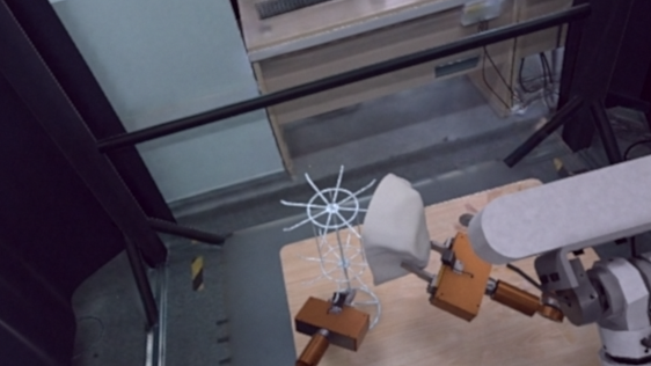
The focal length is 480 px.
Please compare the white wire hook stand at (345, 263) and the cloth cap at (389, 218) and say which is nearer to the camera. Answer: The cloth cap is the nearer one.
Distance of the spot at pixel (536, 261) from the lens? Answer: 353mm.
depth from camera for the spot at pixel (616, 273) Answer: The camera is 314mm from the spot at pixel (616, 273).
What's the depth to the spot at pixel (389, 258)? Answer: It's 976mm away.
